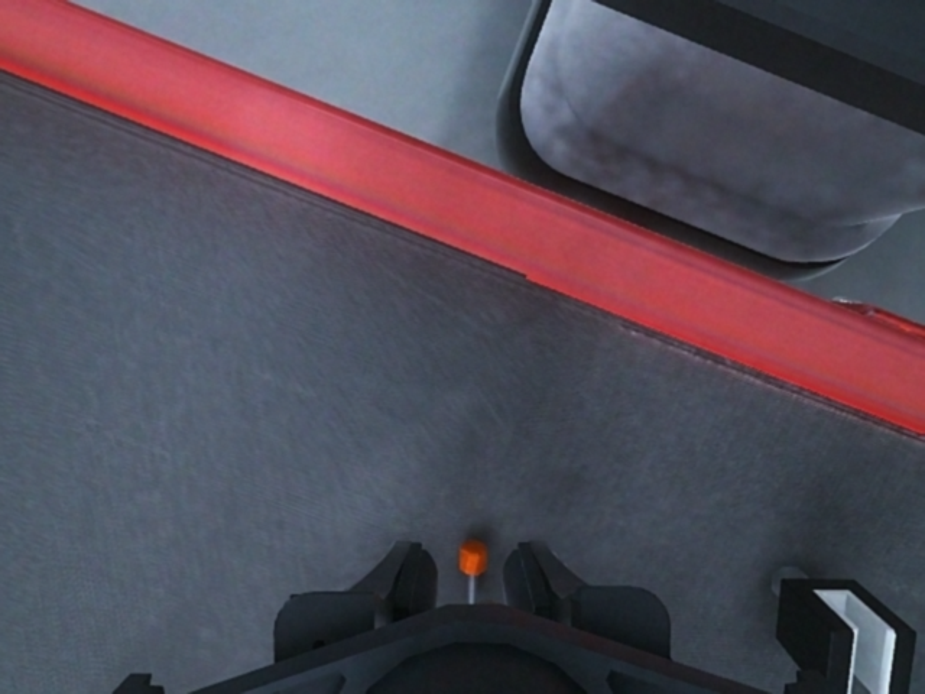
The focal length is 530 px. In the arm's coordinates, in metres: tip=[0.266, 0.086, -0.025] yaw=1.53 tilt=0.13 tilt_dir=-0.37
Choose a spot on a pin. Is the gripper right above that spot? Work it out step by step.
Pin: at (474, 567)
Going straight down, the gripper lands at: (470, 551)
Error right in the picture: about 0.002 m
Error up in the picture: about -0.007 m
Picture right, in the arm's axes = (cos(yaw), sin(yaw)) = (cos(1.53), sin(1.53)) = (0.041, 0.999)
Picture up, in the arm's axes = (-sin(yaw), cos(yaw)) = (-0.999, 0.041)
Move = error right * picture right + error up * picture up = 0.002 * (0.041, 0.999) + (-0.007) * (-0.999, 0.041) = (0.007, 0.002) m
Goal = tip + move = (0.266, 0.086) + (0.007, 0.002) = (0.273, 0.088) m
Length of the move = sqrt(0.007^2 + 0.002^2) = 0.007 m
Lined up (within 0.02 m)? 0.007 < 0.02, so yes
